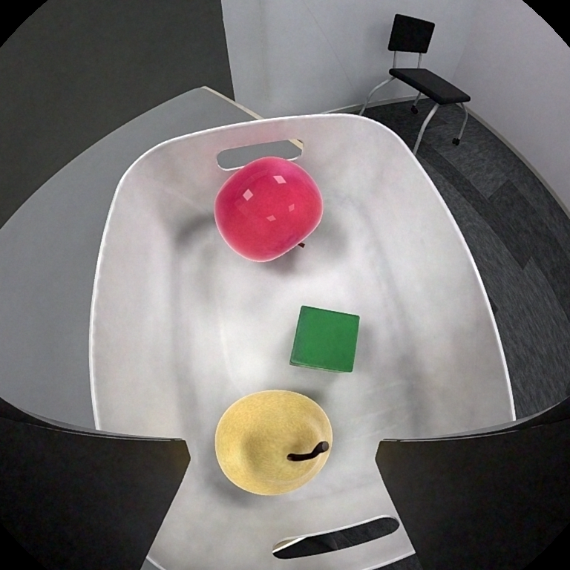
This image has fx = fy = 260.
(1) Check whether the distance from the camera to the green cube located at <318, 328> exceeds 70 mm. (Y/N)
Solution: Y
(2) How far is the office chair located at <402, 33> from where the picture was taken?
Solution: approximately 856 mm
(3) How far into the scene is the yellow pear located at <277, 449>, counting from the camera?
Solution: approximately 94 mm
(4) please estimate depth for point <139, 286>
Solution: approximately 154 mm
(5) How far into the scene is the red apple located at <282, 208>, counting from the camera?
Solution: approximately 152 mm
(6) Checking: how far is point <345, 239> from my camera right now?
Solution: approximately 229 mm
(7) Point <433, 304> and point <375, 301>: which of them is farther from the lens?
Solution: point <375, 301>
